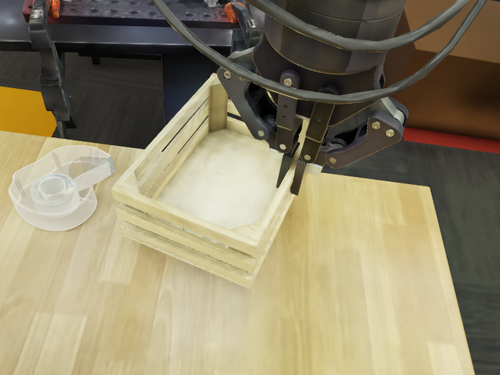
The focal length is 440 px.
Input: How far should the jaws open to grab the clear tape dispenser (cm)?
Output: About 9.8 cm
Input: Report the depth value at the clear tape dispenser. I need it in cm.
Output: About 40.7 cm
